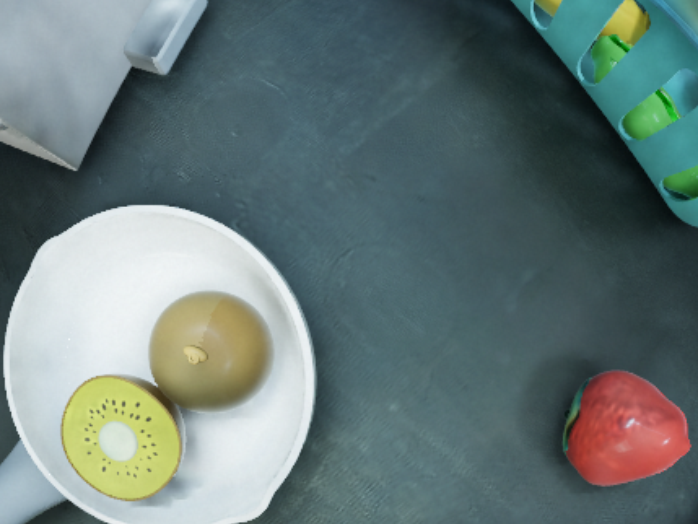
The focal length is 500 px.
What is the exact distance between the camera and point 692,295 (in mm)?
206

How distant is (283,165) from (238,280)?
5.1cm

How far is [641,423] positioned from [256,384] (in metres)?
0.136

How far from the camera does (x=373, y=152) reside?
206 mm

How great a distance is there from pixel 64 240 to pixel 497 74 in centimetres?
19.6

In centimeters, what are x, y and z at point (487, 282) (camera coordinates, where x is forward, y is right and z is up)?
(20.1, 5.7, -0.8)

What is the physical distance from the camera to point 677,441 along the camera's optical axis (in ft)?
0.476

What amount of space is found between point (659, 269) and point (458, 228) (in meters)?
0.103

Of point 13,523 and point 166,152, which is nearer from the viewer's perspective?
point 13,523

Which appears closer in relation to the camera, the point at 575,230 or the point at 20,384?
the point at 20,384

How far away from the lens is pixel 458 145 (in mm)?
209

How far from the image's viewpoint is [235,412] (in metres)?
0.184

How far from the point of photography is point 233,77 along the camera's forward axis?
20.8 cm

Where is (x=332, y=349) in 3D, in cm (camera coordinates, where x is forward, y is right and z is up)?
(19.4, -0.6, -3.4)

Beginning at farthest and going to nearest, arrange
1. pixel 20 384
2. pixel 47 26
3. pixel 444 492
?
1. pixel 444 492
2. pixel 20 384
3. pixel 47 26

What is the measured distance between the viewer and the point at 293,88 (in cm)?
20.9

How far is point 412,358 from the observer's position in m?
0.195
